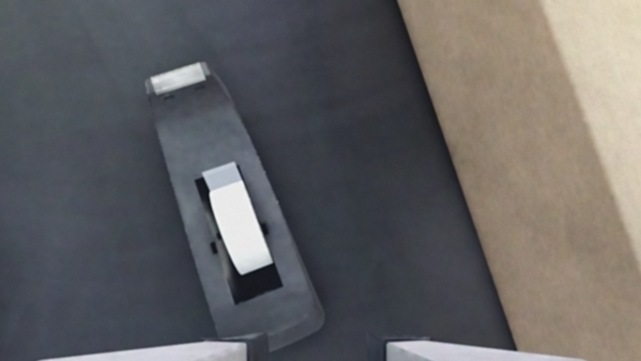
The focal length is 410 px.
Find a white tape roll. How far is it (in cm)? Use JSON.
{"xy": [228, 185], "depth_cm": 23.1}
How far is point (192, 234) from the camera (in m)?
0.23
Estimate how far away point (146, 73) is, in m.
0.28
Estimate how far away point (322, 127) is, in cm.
28.7
